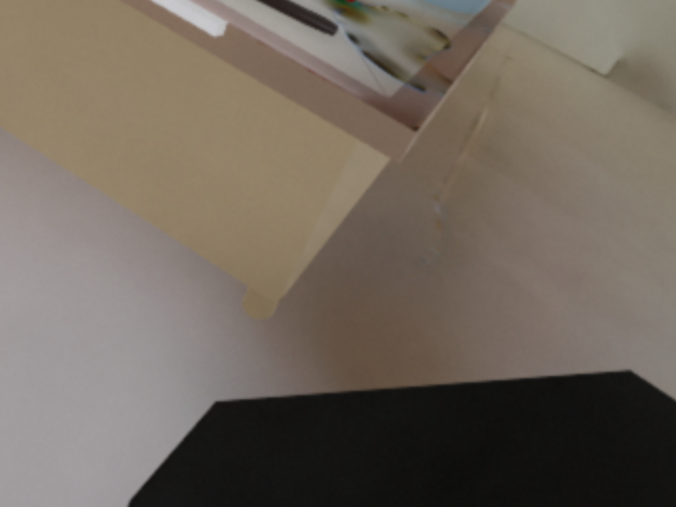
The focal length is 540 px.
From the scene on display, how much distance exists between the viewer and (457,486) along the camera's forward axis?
459 mm

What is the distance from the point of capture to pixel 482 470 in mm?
479

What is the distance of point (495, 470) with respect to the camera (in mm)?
484

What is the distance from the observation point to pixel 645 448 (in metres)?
0.568

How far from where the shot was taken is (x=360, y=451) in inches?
17.62

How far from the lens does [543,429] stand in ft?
1.752

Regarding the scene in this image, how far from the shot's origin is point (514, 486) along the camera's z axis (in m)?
0.480

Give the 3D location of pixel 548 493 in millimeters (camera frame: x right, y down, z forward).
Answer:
(178, 195, 488)

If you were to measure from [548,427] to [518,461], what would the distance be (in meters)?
0.060

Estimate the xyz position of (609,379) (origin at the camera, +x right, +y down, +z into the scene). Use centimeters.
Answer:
(30.1, 13.0, 62.0)

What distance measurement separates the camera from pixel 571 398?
577 millimetres

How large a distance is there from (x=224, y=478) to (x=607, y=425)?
1.278ft

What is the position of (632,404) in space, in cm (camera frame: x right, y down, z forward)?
(31.7, 15.3, 60.6)

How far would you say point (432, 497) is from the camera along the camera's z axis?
1.460 feet
